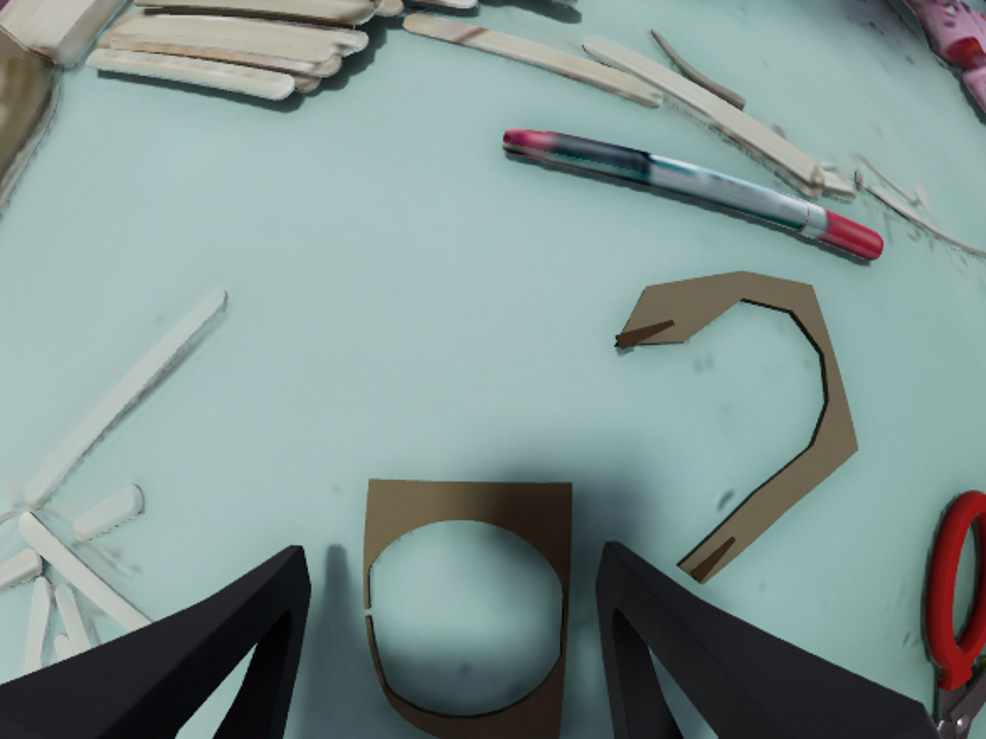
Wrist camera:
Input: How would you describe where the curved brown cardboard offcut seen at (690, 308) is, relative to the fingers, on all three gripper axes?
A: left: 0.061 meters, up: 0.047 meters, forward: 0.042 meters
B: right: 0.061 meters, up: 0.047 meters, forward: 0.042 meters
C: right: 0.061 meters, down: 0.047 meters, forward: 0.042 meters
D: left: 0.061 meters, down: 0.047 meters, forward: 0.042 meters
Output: B
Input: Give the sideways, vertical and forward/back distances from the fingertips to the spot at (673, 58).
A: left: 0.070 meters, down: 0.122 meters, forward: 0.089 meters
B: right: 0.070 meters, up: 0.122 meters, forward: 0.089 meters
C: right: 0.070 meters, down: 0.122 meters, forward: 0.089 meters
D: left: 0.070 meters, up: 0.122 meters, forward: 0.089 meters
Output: B
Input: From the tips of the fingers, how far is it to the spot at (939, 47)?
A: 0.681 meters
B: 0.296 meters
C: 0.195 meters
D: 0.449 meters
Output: B
